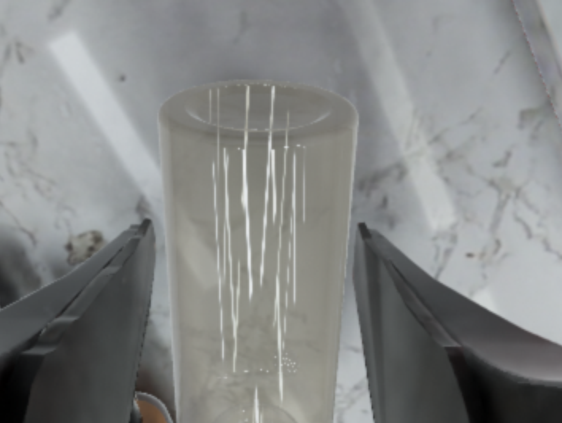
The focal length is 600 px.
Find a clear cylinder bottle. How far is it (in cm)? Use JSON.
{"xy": [240, 240], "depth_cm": 11.5}
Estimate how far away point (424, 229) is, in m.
0.163
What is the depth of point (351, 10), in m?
0.138
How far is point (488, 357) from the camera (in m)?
0.075
